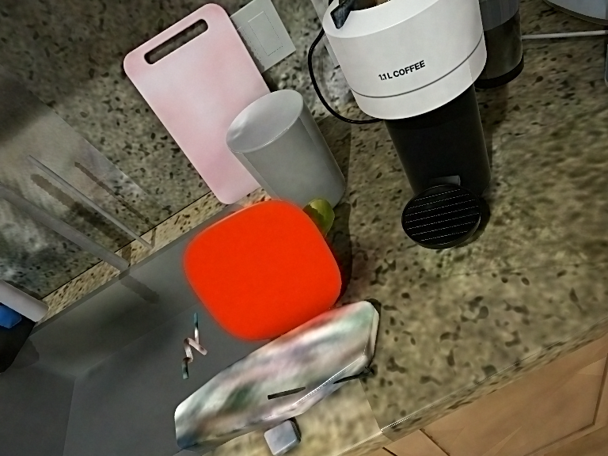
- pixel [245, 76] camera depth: 692 millimeters
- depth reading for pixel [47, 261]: 868 millimeters
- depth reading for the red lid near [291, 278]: 520 millimeters
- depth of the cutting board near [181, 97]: 690 millimeters
